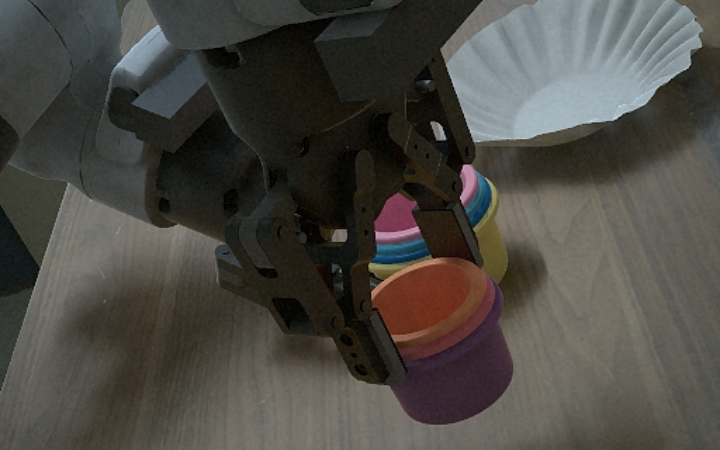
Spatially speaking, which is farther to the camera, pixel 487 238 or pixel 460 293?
pixel 487 238

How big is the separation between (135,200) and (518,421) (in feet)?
0.901

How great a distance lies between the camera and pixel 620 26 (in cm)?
94.8

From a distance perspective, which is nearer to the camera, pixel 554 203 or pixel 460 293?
pixel 460 293

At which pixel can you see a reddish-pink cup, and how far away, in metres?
(405, 353), 0.610 metres

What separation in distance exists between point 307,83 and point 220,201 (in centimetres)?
28.9

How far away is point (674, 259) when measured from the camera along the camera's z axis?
753mm

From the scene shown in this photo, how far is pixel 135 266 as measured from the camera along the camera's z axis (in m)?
0.982

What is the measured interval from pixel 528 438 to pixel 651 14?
0.361m

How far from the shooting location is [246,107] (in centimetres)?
55.0

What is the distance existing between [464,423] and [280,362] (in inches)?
5.74

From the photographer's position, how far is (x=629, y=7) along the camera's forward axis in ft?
3.109

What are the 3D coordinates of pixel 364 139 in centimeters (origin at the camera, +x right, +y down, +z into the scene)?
(0.2, -3.5, 58.8)

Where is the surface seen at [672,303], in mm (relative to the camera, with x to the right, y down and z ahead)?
(156, 39, 724)

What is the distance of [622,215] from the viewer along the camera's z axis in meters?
0.804

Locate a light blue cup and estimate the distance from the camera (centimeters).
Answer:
(394,249), 76.2 centimeters

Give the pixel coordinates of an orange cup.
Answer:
(419, 315)

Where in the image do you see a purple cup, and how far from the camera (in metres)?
(471, 386), 0.623 metres

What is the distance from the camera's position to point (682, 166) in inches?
32.31

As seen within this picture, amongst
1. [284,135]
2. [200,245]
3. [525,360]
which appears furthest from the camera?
[200,245]

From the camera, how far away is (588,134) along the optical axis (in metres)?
0.876
